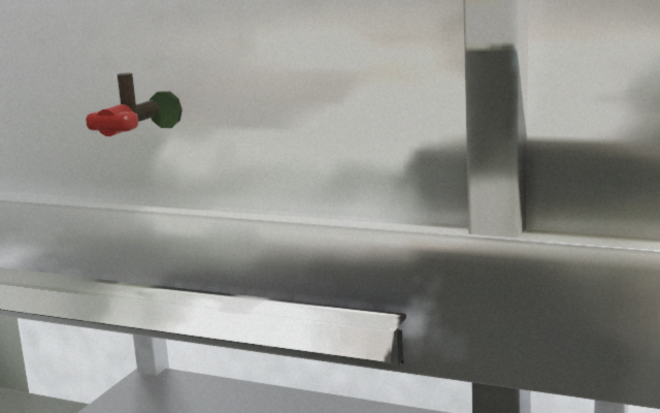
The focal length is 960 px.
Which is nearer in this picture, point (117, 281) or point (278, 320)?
point (278, 320)

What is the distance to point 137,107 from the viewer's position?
0.775 metres

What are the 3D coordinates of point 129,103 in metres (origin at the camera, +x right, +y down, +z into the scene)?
(-0.160, -0.082, 0.764)

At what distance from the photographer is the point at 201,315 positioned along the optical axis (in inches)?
30.21

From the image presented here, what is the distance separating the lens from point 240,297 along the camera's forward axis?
777mm

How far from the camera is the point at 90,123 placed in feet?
2.462

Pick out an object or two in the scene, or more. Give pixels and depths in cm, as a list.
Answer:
- red knob (103, 122): 74.5 cm
- brown branching stem (150, 107): 78.7 cm
- long metal strip (352, 329): 71.2 cm

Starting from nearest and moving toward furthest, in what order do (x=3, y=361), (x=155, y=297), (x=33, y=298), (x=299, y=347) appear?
(x=299, y=347) → (x=155, y=297) → (x=33, y=298) → (x=3, y=361)

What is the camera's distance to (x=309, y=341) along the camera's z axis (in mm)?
730

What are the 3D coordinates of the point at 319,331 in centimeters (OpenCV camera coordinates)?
(-0.8, 9.5, 72.5)

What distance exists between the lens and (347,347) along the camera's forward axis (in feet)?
2.353

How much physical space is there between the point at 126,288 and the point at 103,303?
22 mm

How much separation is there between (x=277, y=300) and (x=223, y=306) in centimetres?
4.4

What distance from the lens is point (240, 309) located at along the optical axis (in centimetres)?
75.3

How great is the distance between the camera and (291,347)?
738 millimetres

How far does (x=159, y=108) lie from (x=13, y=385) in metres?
1.326

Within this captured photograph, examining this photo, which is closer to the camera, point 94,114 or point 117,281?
point 94,114

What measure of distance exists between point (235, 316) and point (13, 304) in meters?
0.229
